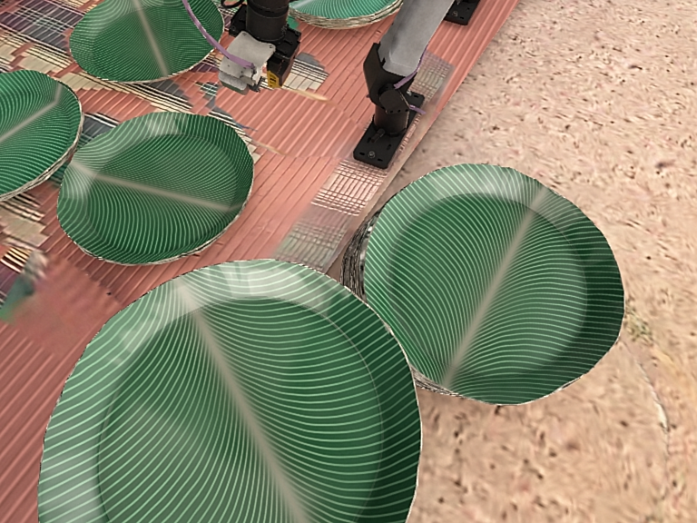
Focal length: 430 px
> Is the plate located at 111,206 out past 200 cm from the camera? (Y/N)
N.
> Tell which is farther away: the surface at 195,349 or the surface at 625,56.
The surface at 625,56.
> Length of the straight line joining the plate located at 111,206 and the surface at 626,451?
85 cm.
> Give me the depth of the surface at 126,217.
72 cm.
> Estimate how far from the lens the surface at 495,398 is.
48 cm.
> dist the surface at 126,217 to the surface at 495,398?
63 cm.
